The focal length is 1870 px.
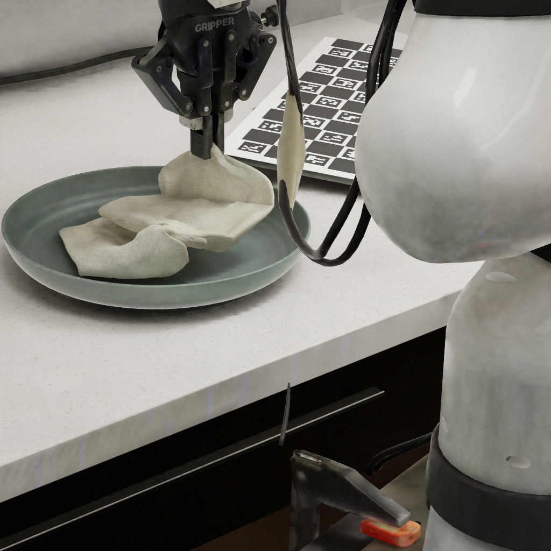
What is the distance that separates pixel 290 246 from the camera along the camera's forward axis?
1.524 meters

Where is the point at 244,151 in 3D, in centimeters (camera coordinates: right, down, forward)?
(-2.8, -11.2, 169.0)

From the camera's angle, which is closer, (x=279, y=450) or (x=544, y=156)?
(x=544, y=156)

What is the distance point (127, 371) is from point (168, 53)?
0.270m

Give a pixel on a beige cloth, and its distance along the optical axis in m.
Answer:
[160,242], 1.432 m

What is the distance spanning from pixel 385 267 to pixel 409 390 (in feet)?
0.336

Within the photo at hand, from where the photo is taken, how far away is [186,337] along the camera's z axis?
1.402 metres

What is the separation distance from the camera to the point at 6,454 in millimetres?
1239

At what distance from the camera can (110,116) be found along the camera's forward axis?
184.4 cm

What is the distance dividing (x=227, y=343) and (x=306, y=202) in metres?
0.287

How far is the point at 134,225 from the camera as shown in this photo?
4.890 feet

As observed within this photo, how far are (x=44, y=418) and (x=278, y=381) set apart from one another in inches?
7.42

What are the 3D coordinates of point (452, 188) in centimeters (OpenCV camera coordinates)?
(8.4, -4.2, 89.0)

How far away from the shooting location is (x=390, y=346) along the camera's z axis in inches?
57.26

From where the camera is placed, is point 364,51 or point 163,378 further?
point 364,51

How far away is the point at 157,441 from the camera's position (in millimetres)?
1348

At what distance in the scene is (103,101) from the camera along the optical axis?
1.884 m

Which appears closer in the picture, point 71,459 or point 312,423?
point 71,459
